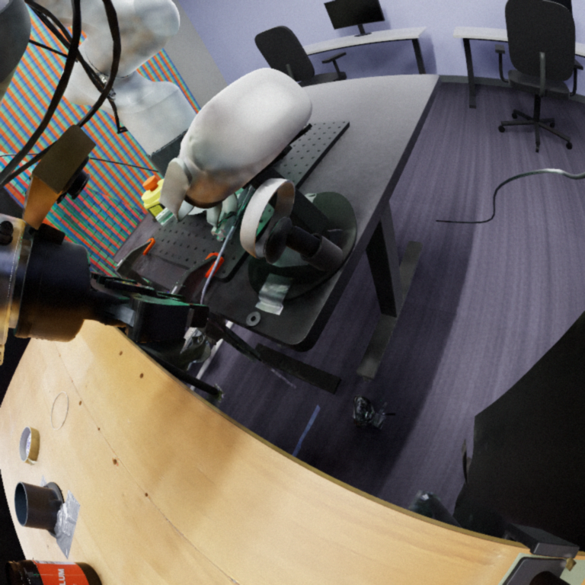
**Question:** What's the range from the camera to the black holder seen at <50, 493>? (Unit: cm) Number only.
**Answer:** 26.5

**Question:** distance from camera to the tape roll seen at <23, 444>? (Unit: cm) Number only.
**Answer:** 35.9

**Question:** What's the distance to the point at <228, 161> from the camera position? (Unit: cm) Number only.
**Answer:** 22.1

